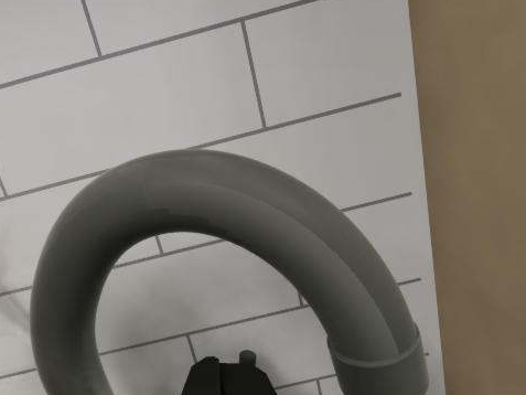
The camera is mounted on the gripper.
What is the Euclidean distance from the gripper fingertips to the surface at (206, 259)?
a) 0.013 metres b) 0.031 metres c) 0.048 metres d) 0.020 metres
c
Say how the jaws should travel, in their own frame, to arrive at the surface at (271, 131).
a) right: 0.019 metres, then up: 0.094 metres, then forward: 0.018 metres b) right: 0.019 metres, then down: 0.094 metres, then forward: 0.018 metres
a
